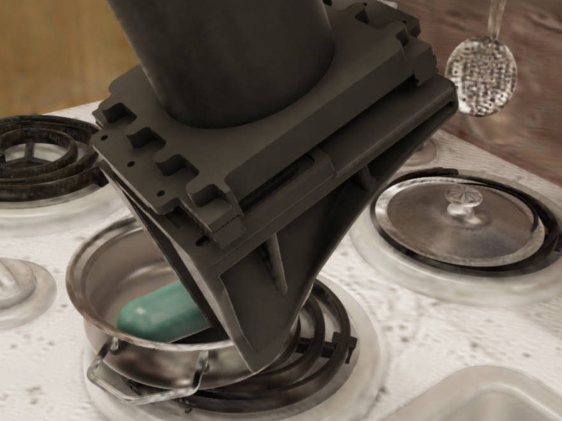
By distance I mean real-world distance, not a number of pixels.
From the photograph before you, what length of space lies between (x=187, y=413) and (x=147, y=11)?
17.7 centimetres

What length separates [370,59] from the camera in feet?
0.77

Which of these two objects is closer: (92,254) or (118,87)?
(118,87)

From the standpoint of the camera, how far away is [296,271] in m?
0.28

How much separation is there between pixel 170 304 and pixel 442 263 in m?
0.16

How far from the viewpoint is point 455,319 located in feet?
1.31

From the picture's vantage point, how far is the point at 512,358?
375 mm

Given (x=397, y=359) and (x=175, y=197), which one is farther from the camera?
(x=397, y=359)

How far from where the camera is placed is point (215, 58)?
0.21m

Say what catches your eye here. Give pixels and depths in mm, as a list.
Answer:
- pot lid (480, 226): 431 mm
- hanging skimmer ladle (487, 43): 472 mm

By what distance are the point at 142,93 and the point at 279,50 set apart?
59 mm

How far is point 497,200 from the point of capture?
1.516 feet

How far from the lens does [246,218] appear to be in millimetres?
229

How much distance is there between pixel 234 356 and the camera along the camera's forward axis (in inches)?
12.30

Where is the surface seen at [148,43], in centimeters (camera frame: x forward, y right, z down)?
(21.8, -3.5, -4.5)

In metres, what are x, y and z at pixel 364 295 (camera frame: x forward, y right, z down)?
(0.412, 0.043, 0.044)

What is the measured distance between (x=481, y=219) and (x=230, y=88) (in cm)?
25.1

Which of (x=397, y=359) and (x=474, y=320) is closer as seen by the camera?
(x=397, y=359)
